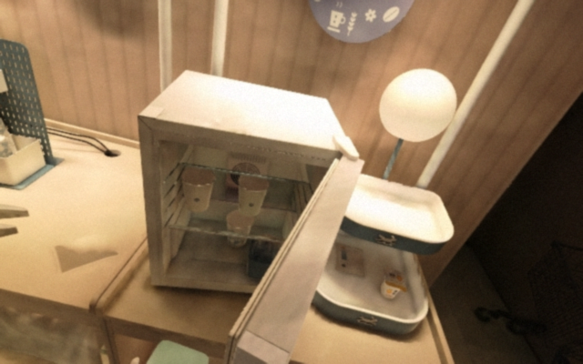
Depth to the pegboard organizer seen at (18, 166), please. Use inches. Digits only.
34.3
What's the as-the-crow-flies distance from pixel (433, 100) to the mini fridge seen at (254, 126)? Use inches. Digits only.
18.3
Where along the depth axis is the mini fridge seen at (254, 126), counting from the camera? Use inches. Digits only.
20.6
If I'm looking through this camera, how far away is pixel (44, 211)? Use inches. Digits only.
32.6
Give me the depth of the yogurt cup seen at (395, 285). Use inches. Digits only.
31.7
